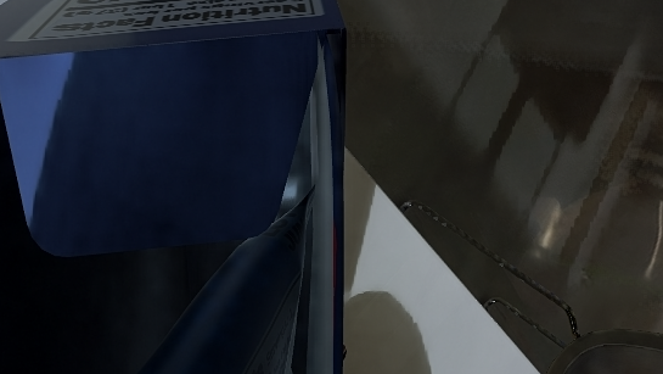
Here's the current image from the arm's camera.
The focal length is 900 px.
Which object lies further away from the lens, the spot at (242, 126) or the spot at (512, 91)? The spot at (512, 91)
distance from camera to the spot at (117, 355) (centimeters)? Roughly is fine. Around 17 cm
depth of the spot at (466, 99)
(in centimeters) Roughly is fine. Around 184 cm
